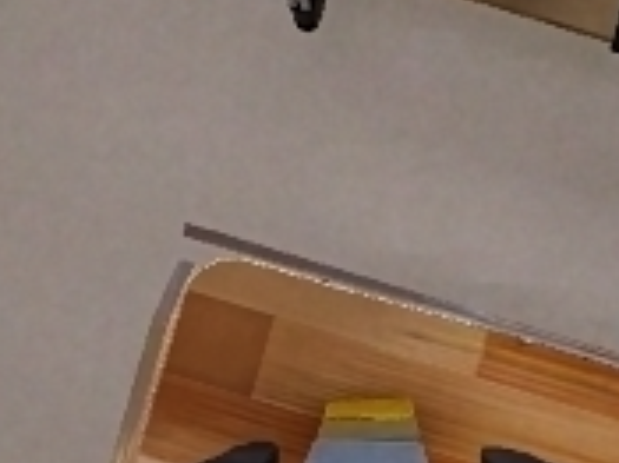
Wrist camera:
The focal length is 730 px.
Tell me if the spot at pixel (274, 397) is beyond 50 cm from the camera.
no

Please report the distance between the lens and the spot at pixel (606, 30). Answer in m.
0.612 m

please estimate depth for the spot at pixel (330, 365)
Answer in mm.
255 mm

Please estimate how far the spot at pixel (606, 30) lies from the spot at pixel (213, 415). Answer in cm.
50.8 cm

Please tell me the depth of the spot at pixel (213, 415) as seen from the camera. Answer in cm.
25.8 cm

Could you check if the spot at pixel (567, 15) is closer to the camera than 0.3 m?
no

